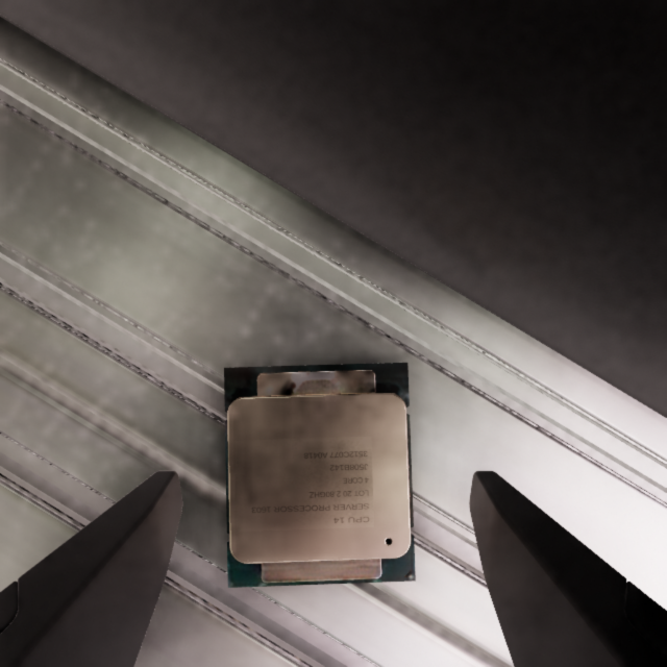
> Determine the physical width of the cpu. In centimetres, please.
4.3 centimeters.
